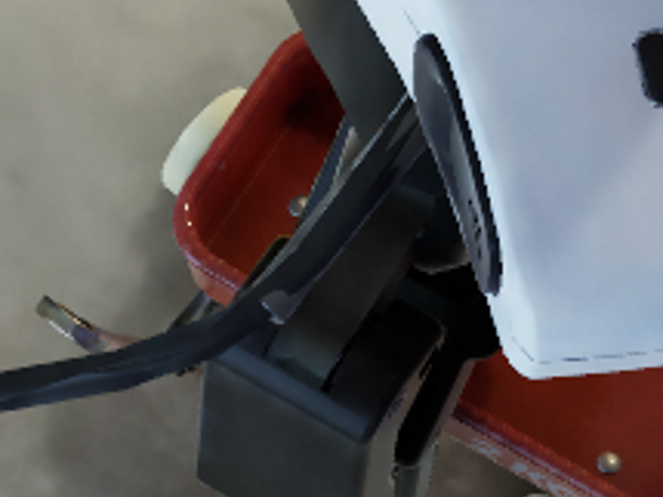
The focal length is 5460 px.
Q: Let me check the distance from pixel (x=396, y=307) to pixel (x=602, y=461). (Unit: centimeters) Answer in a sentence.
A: The distance separating pixel (x=396, y=307) and pixel (x=602, y=461) is roughly 11.3 cm.
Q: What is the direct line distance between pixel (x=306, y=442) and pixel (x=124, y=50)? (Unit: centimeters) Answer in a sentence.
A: A string stretched from pixel (x=306, y=442) to pixel (x=124, y=50) would measure 17.1 cm.
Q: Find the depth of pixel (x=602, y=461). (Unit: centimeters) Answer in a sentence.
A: The photo places pixel (x=602, y=461) at a depth of 86.9 cm.
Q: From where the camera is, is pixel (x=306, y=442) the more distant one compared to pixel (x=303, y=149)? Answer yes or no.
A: No.
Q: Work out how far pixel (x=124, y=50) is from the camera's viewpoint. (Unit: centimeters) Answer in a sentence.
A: Seen from the camera, pixel (x=124, y=50) lies at a depth of 92.2 cm.
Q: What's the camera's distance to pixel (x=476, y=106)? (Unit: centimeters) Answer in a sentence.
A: The distance from the camera to pixel (x=476, y=106) comes out to 66.2 cm.
